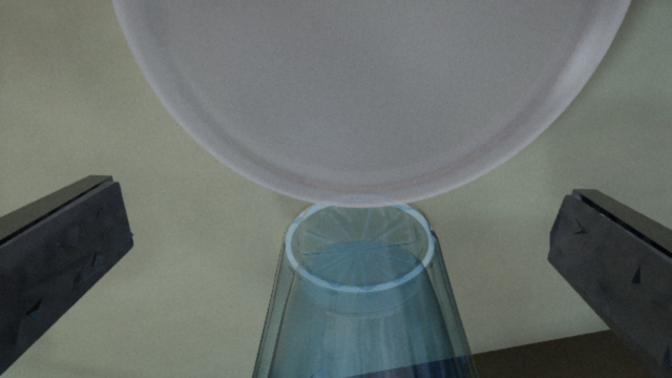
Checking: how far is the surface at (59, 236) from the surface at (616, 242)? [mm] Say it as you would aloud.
Eighty-six millimetres
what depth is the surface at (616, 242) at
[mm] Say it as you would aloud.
Fifty-five millimetres
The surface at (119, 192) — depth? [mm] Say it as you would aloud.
Sixty-nine millimetres
